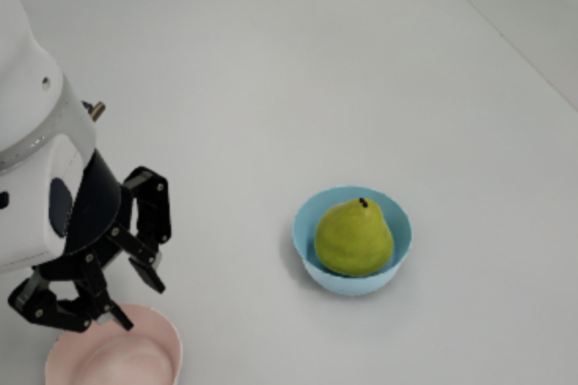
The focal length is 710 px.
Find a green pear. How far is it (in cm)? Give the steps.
Position in the image: (360, 247)
Opposite edges: (315, 251), (387, 227)
Span in pixels = √((387 − 315)² + (251 − 227)²) = 76 px
Actual span ≈ 7.6 cm
Distance = focal length × actual span / span in pixels = 710 × 7.6 / 76 = 71.0 cm
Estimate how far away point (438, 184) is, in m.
0.804
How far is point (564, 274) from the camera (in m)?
0.713
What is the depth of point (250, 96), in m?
0.925
